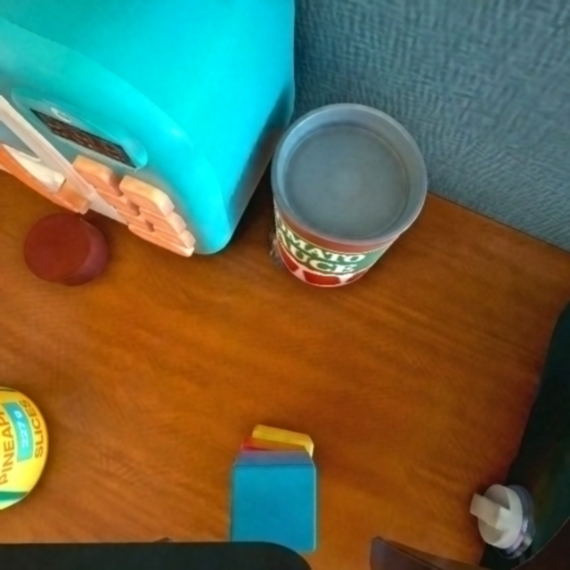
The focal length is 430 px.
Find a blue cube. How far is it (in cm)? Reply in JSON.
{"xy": [267, 498], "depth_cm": 15.3}
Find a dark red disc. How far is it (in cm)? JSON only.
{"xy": [63, 248], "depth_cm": 24.1}
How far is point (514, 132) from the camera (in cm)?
20.1
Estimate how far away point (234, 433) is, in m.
0.240
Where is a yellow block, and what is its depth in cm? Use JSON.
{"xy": [270, 434], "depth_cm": 21.3}
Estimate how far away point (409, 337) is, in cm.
25.3
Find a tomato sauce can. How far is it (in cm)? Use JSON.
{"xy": [326, 187], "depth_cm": 19.5}
